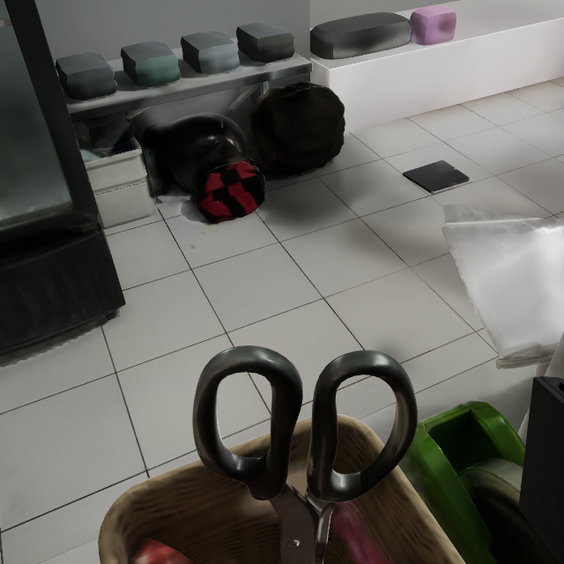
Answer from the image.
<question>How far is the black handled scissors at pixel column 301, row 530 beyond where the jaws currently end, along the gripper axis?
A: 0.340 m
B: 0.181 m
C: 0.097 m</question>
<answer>C</answer>
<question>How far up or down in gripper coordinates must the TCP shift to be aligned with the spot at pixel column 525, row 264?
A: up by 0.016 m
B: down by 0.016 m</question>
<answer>B</answer>
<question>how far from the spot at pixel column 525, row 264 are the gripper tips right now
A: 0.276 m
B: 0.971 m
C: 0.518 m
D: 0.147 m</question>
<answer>A</answer>
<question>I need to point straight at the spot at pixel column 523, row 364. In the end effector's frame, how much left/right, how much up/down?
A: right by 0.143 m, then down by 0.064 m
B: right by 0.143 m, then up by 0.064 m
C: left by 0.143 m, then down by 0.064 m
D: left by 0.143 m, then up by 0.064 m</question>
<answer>A</answer>
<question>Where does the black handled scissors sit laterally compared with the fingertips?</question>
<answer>right by 0.014 m</answer>
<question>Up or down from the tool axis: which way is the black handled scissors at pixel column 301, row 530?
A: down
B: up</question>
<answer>A</answer>
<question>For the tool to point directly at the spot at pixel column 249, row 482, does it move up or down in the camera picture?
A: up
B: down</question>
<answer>B</answer>
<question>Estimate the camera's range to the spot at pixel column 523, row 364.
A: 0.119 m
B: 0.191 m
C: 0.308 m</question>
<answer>C</answer>
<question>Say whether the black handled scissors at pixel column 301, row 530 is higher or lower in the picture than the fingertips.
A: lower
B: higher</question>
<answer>A</answer>
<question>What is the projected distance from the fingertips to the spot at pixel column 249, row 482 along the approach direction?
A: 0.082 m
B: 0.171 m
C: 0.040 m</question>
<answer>A</answer>
